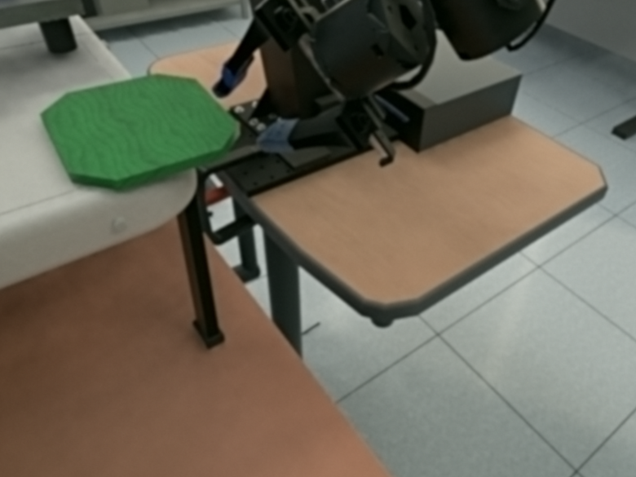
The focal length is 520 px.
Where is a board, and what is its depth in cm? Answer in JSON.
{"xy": [165, 121], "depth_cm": 39.1}
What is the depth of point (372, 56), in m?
0.30
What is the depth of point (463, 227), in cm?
64.1
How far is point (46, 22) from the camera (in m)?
0.46
